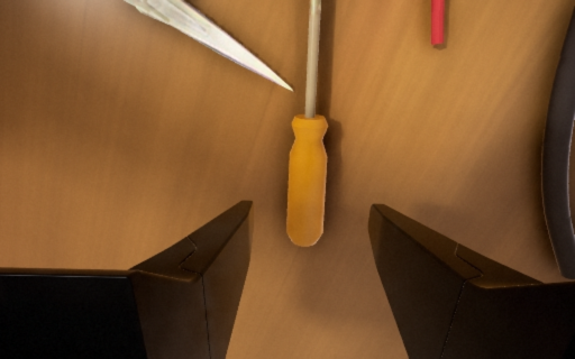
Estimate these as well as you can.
Does the red wire @ (435, 15) or the spot at pixel (212, 292) sit farther from the camera? the red wire @ (435, 15)
which is nearer, the spot at pixel (315, 209) or the spot at pixel (458, 278) the spot at pixel (458, 278)
How far is the scissors @ (215, 34) from me, looking through this camera? ~12.0 centimeters
I'm trying to tell which is farther from the camera, the spot at pixel (416, 298) or the screwdriver @ (302, 223). the screwdriver @ (302, 223)
